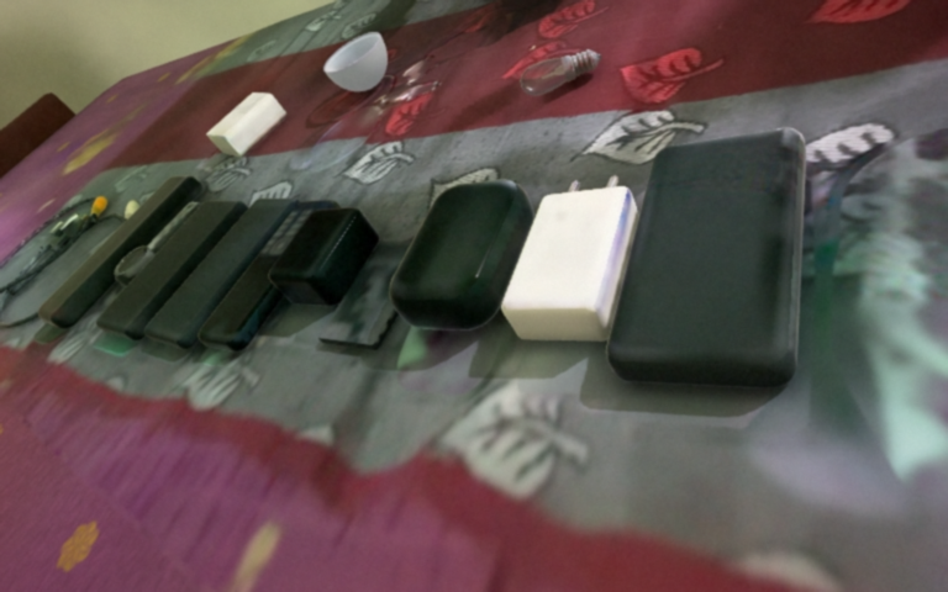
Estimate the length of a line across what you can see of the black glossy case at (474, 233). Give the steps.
True size: about 8.8 cm
Edges: (427, 329), (502, 178)
Size in the image = sqrt((502 - 427)^2 + (329 - 178)^2) = 169 px
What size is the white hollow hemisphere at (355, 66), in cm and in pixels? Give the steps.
True size: about 5.5 cm
Edges: (330, 79), (386, 51)
Size in the image = sqrt((386 - 330)^2 + (79 - 51)^2) = 63 px
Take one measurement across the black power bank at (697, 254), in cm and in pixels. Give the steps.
True size: about 6.4 cm
Edges: (629, 252), (800, 259)
Size in the image = sqrt((800 - 629)^2 + (259 - 252)^2) = 171 px
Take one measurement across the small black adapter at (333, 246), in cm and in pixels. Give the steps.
True size: about 7.0 cm
Edges: (292, 303), (360, 210)
Size in the image = sqrt((360 - 292)^2 + (303 - 210)^2) = 115 px
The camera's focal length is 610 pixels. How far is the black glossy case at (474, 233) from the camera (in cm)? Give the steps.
Distance from the camera = focal length * true size / size in the image = 610 * 8.8 / 169 = 31.8 cm
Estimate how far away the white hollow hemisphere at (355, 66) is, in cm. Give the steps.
Distance from the camera = focal length * true size / size in the image = 610 * 5.5 / 63 = 53.3 cm
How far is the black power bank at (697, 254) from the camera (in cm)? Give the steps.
Distance from the camera = focal length * true size / size in the image = 610 * 6.4 / 171 = 22.8 cm
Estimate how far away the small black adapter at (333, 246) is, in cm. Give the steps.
Distance from the camera = focal length * true size / size in the image = 610 * 7.0 / 115 = 37.1 cm
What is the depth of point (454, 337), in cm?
30.2
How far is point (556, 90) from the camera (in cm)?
41.7
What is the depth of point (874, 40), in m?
0.305
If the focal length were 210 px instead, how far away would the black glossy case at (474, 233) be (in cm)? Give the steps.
Distance from the camera = focal length * true size / size in the image = 210 * 8.8 / 169 = 10.9 cm
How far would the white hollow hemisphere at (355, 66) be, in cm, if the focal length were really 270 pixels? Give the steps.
Distance from the camera = focal length * true size / size in the image = 270 * 5.5 / 63 = 23.6 cm
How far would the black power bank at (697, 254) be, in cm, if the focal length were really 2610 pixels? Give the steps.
Distance from the camera = focal length * true size / size in the image = 2610 * 6.4 / 171 = 97.7 cm
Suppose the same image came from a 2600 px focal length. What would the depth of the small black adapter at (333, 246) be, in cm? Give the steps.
Distance from the camera = focal length * true size / size in the image = 2600 * 7.0 / 115 = 158.3 cm
